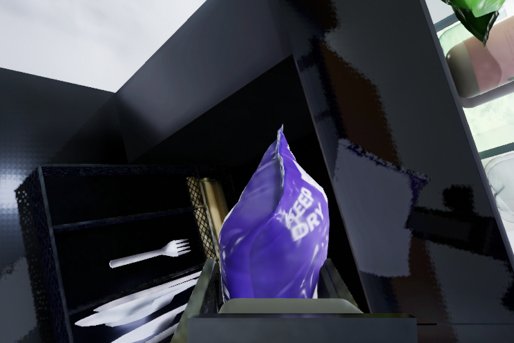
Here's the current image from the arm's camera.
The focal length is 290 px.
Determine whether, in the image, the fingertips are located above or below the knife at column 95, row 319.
The fingertips appear above the knife at column 95, row 319 in the image.
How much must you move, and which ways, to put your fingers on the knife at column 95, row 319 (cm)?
Looks like 19.8 cm to the left, 16.3 cm down and 16.4 cm forward.
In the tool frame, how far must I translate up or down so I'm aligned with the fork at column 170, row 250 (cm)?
The TCP, moving up or down in gripper coordinates to center on the fork at column 170, row 250, needs to go 13.5 cm down.
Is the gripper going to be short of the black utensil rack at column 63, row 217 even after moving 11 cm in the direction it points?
Yes
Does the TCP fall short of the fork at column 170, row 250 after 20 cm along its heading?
Yes
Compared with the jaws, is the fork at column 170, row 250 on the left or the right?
Left!
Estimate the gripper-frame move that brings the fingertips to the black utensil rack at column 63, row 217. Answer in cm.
The fingertips will meet the black utensil rack at column 63, row 217 after a gripper-frame move of 24.1 cm to the left, 5.0 cm down and 20.8 cm forward.
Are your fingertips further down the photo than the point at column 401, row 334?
No.
